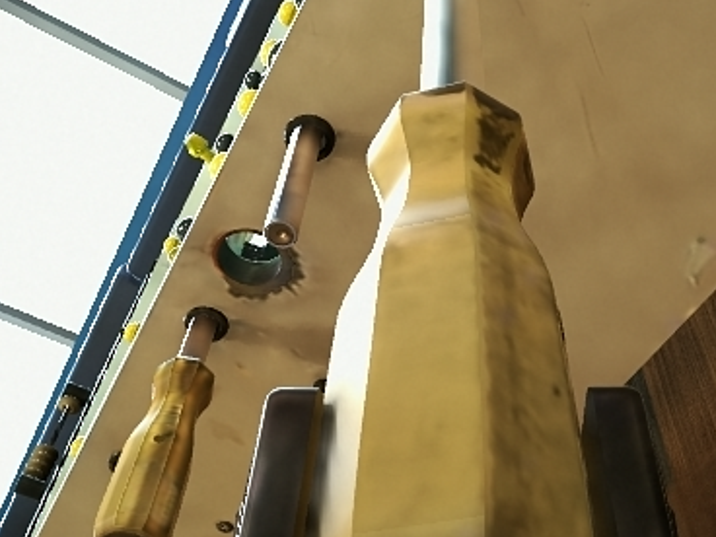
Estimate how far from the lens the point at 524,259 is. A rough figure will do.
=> about 13 cm
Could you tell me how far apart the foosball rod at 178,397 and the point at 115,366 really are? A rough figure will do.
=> about 77 cm
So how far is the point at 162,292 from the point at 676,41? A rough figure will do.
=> about 33 cm
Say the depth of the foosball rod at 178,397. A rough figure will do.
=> about 50 cm
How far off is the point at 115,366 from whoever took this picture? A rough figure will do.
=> about 123 cm
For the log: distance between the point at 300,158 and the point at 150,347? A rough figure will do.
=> about 20 cm
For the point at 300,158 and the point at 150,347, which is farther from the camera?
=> the point at 150,347
